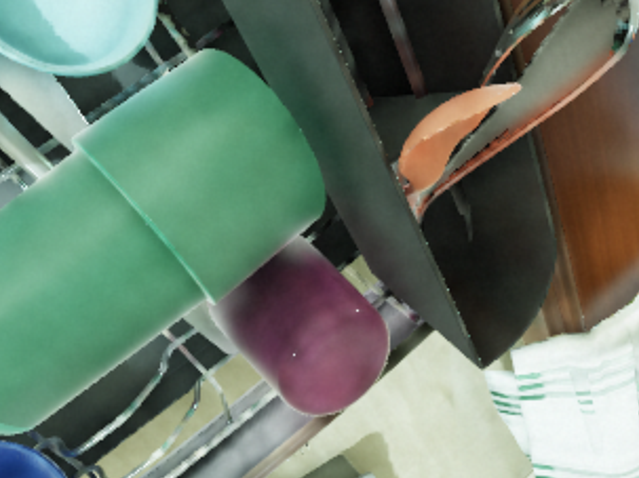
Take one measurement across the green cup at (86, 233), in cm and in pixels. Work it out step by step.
Actual size: about 6.7 cm
Edges: (46, 174), (157, 336)
Apparent size = sqrt((157 - 46)^2 + (336 - 174)^2) = 196 px
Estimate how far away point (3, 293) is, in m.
0.118
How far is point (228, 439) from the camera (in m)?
0.234
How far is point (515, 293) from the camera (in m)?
0.187
